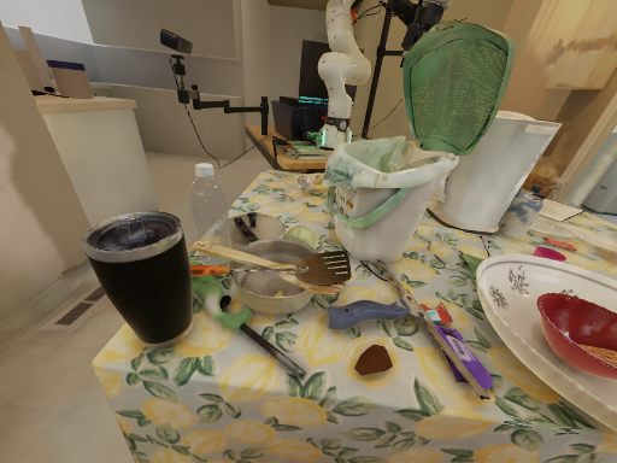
Question: How far does the camera sit from the red bowl located at (570, 321)? Round it.
Answer: about 38 centimeters

Question: How far would I have to move to get from the plastic water bottle located at (212, 223) to the bin liner bag located at (344, 168) in a straight line? Round it.
Answer: about 26 centimeters

Question: Determine the distance from the red bowl located at (570, 321) to the utensil located at (404, 306). Round it.
Answer: about 28 centimeters

Question: Say the depth of the black tumbler located at (140, 248). Round it.
Answer: about 22 centimeters

